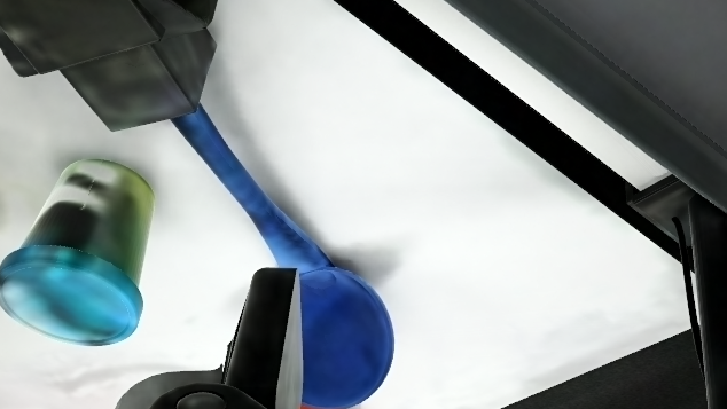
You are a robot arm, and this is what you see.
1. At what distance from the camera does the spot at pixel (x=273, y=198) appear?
Around 55.0 centimeters.
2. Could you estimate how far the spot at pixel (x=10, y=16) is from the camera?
Looks like 41.0 centimeters.
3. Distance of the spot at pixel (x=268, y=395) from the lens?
Maybe 11.9 centimeters.
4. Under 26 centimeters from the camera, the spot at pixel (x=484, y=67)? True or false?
false
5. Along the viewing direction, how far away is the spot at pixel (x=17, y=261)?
That's 48.8 centimeters.
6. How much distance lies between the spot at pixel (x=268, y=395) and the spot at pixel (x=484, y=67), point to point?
About 34.8 centimeters.
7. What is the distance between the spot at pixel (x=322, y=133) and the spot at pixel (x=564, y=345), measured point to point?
21.6 centimeters or so.
